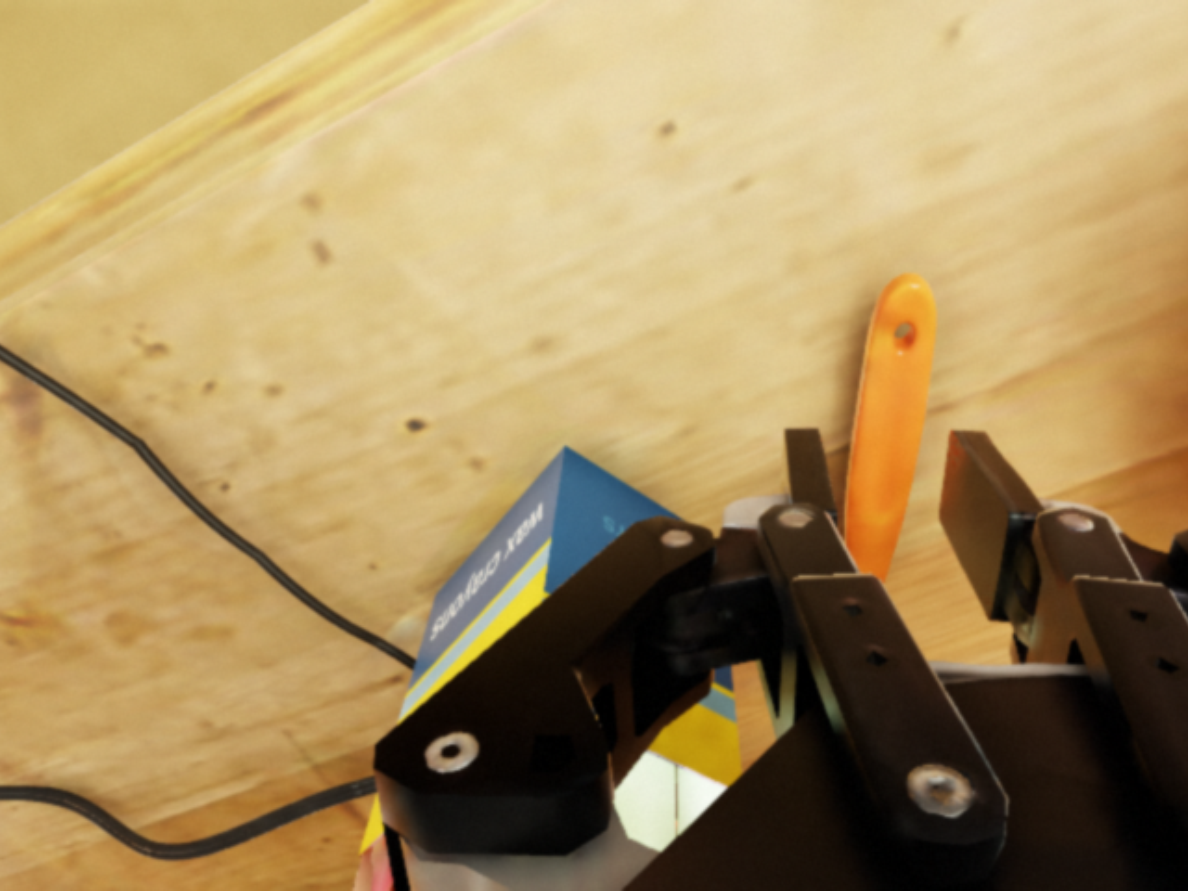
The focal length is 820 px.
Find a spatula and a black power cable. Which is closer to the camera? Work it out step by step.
Spatula: pixel (875, 500), depth ≈ 22.4 cm
Black power cable: pixel (221, 841), depth ≈ 28.7 cm
Depths: 22.4 < 28.7
Closer: spatula
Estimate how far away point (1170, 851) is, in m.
0.07
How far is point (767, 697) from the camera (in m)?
0.12
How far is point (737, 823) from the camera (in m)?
0.08
